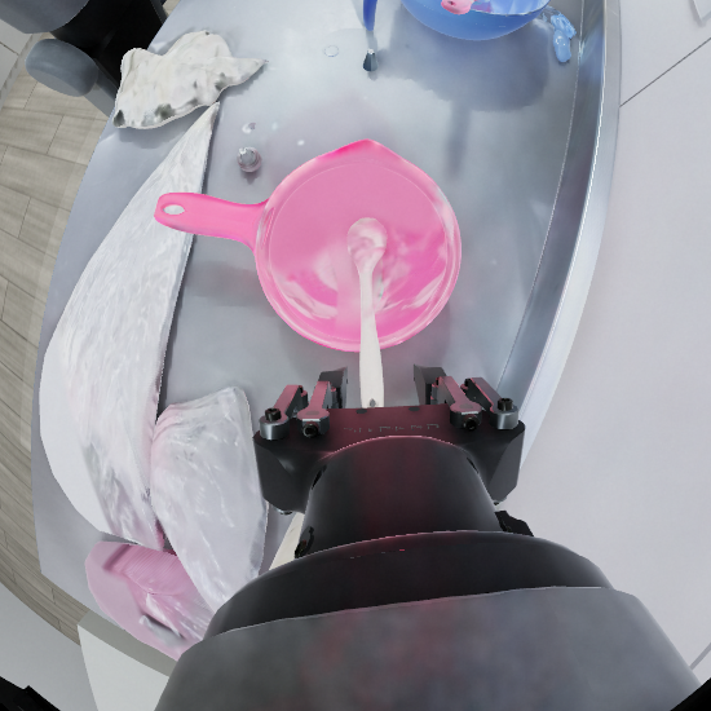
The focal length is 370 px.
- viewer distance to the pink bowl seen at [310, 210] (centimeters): 33.2
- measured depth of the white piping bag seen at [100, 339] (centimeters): 34.9
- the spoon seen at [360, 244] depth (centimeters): 33.4
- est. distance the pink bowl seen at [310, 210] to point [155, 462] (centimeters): 32.5
